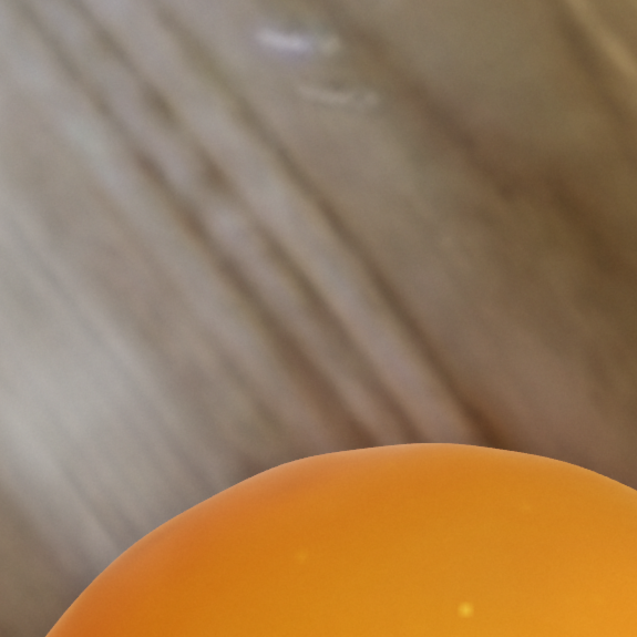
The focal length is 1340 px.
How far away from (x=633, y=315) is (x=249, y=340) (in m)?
0.04

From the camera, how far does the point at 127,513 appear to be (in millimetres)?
150

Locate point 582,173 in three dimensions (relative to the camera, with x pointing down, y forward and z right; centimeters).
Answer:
(-1.6, 14.7, 2.9)

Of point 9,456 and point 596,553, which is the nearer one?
point 596,553

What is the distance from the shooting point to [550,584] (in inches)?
3.39

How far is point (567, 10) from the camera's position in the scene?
147mm

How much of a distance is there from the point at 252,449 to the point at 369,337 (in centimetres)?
1.8

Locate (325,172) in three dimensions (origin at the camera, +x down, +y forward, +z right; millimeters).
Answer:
(-16, 149, 1)

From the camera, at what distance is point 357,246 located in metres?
0.15

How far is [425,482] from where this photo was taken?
96 millimetres

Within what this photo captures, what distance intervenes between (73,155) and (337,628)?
82 mm

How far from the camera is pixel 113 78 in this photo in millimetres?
151

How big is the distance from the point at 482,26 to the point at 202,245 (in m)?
0.04

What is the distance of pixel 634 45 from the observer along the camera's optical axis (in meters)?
0.15

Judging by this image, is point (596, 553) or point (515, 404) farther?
point (515, 404)

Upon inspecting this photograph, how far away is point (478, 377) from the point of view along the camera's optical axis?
14.7 cm

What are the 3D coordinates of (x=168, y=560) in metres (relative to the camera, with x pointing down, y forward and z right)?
(0.017, 0.097, -0.011)

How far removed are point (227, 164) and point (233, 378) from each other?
24mm

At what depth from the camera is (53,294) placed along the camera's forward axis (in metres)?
0.15
